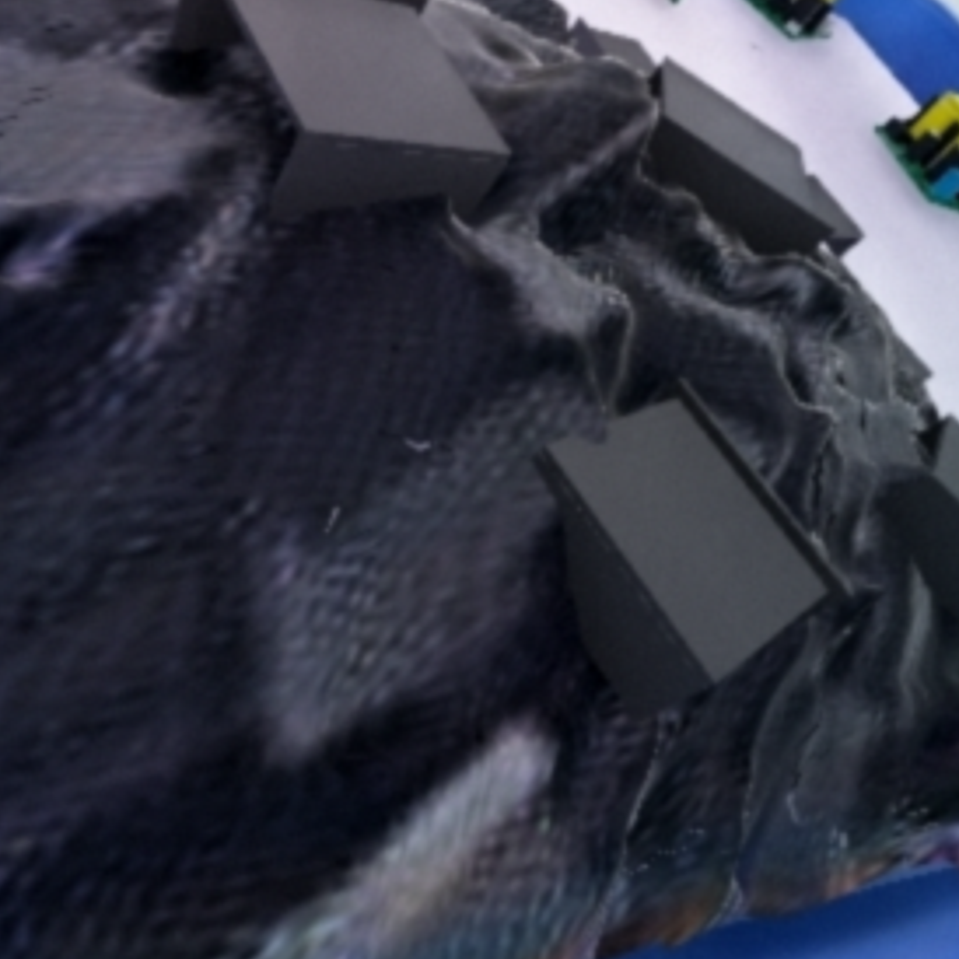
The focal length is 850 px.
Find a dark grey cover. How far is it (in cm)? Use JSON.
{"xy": [694, 582], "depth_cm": 6.4}
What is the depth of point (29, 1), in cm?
7.4
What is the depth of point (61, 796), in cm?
5.2
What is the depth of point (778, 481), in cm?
8.1
